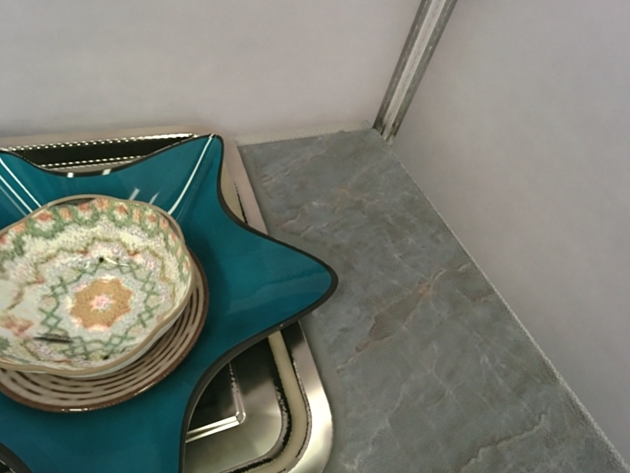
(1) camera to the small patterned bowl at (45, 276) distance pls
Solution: approx. 196 mm
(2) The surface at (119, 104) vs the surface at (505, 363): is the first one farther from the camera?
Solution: yes
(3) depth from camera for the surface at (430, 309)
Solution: approx. 263 mm
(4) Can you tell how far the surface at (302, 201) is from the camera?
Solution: approx. 300 mm
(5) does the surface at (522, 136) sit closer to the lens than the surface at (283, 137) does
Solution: yes
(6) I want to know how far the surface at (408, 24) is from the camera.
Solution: approx. 338 mm
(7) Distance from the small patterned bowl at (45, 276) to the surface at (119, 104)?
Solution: approx. 152 mm
